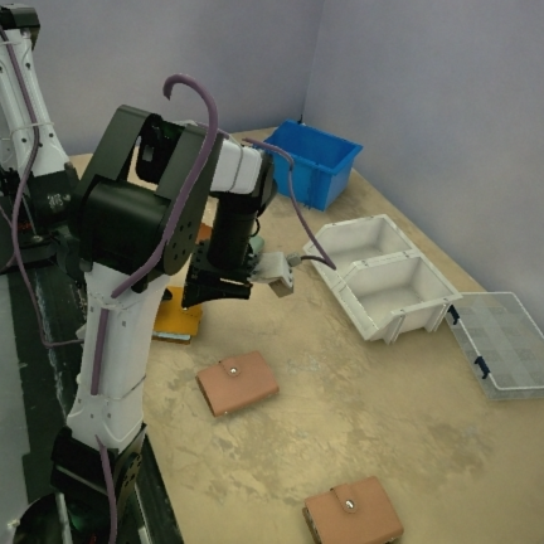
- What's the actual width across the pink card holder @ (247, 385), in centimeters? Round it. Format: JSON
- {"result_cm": 11}
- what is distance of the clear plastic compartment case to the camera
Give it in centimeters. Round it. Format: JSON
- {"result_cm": 81}
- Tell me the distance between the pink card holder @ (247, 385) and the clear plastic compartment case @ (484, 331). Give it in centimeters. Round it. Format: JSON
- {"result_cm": 42}
